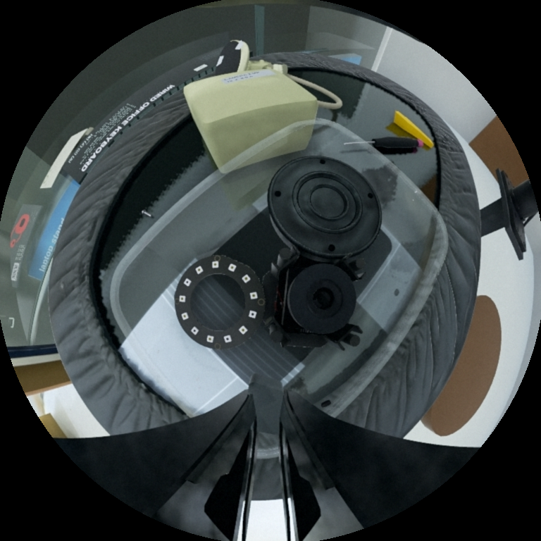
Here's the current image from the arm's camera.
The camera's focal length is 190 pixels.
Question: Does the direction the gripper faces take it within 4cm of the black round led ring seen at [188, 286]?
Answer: No.

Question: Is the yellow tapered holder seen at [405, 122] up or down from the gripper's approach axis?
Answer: up

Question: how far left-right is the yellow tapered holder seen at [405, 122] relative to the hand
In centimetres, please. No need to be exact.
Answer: 17 to the right

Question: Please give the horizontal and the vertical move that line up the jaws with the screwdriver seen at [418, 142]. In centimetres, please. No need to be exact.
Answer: 17 to the right; 20 up

